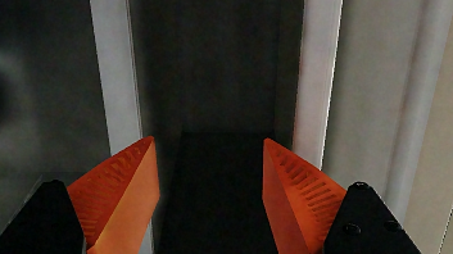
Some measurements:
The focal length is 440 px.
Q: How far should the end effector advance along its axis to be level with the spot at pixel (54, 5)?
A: 36.9 cm
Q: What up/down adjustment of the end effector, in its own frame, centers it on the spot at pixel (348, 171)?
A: 4.3 cm down
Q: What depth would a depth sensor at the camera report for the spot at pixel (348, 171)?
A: 24.0 cm
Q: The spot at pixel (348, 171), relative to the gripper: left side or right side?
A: right
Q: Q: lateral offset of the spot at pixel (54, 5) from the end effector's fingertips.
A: 18.4 cm to the left
